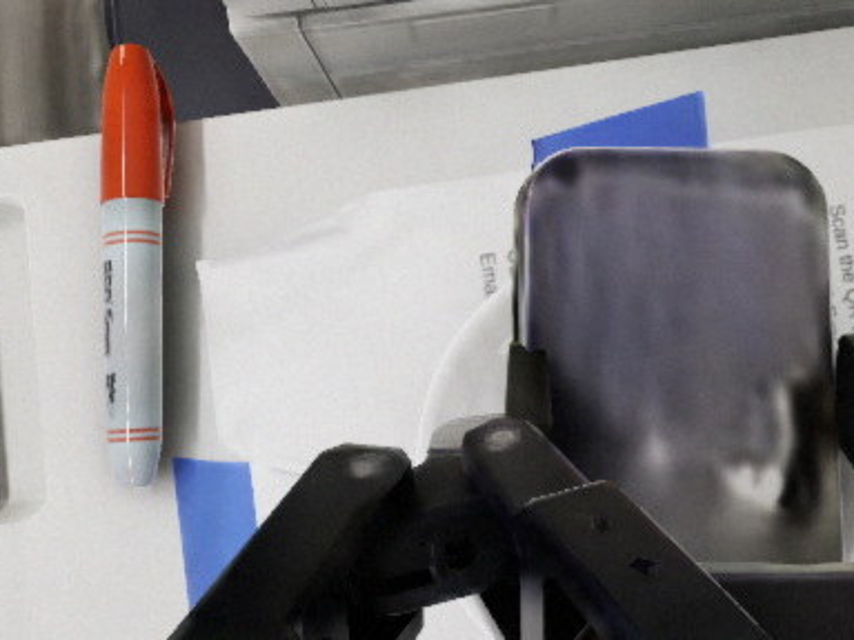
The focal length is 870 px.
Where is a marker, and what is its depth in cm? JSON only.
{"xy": [123, 274], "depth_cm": 26.2}
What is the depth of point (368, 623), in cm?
12.1
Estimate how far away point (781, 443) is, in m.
0.158
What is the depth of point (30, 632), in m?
0.268
